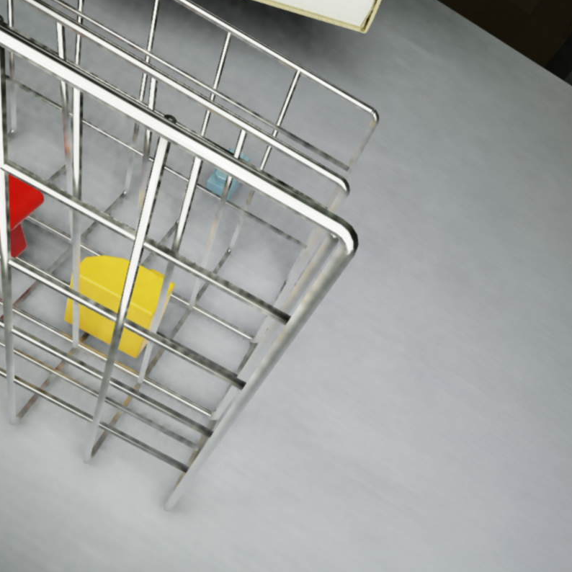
The wire basket at (x=307, y=208) is how far from the camera? In centimeters, please. -> Approximately 8.5 centimeters
distance camera point (x=287, y=363)
In centimeters, please. -> Approximately 25.6 centimeters
Checking: how far is point (x=109, y=297) from my camera right now? In centimeters, please. -> Approximately 20.5 centimeters
Is point (x=91, y=9) set back farther from the camera than point (x=83, y=282)? Yes or no? -> Yes
Give me the range from the camera to point (x=349, y=325). In centimeters, please. -> Approximately 28.1 centimeters
